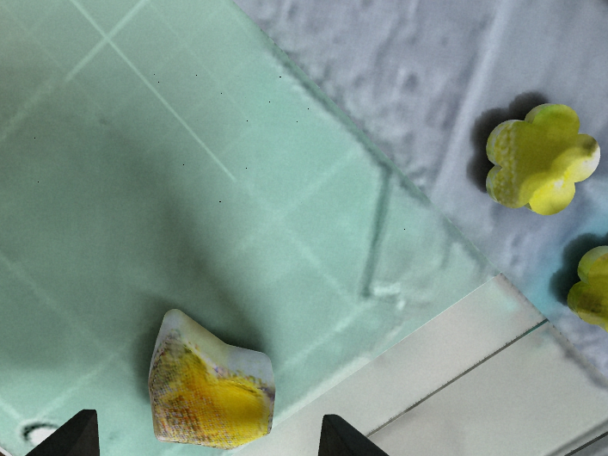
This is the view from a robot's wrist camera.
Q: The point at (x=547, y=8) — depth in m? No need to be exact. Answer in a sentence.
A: The z-distance from the camera to the point at (x=547, y=8) is 0.11 meters.
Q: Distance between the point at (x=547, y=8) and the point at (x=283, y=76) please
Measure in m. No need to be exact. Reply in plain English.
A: Straight-line distance, the point at (x=547, y=8) to the point at (x=283, y=76): 0.05 meters.
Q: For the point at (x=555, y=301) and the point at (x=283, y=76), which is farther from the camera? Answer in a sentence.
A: Of the pair the point at (x=555, y=301) and the point at (x=283, y=76), the one farther out is the point at (x=555, y=301).
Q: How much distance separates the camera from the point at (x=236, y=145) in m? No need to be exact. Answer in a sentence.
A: From the look of it, the point at (x=236, y=145) is 0.11 meters from the camera.
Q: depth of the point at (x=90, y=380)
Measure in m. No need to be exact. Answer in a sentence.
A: The point at (x=90, y=380) sits 0.12 meters from the camera.
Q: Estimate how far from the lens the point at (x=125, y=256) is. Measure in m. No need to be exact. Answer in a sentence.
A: Looking through the camera, the point at (x=125, y=256) is about 0.11 meters away.
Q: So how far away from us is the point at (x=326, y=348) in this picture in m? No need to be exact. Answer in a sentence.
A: The camera sees the point at (x=326, y=348) at a depth of 0.13 meters.
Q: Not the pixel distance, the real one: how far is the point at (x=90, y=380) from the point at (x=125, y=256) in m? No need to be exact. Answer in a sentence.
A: Measured point to point, the point at (x=90, y=380) and the point at (x=125, y=256) are 0.03 meters apart.
